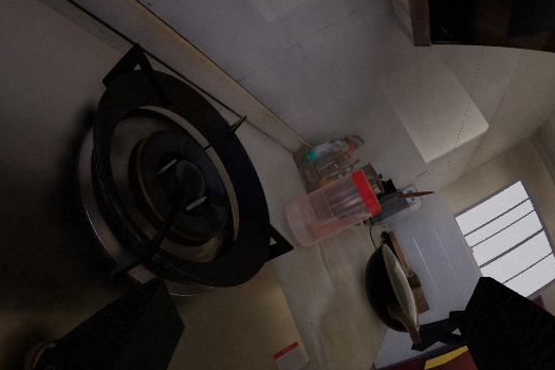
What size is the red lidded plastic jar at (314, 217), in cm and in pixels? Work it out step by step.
Actual span ~ 15.6 cm
Edge pixels: (289, 230), (360, 194)
Apparent span = sqrt((360 - 289)**2 + (230 - 194)**2) = 80 px
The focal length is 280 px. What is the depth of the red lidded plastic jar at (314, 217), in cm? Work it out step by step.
Distance = focal length * actual span / apparent span = 280 * 15.6 / 80 = 54.6 cm
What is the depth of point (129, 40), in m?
0.31
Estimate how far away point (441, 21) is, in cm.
39.6
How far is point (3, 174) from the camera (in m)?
0.10
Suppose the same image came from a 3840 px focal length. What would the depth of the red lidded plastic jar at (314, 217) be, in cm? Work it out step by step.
Distance = focal length * actual span / apparent span = 3840 * 15.6 / 80 = 748.8 cm
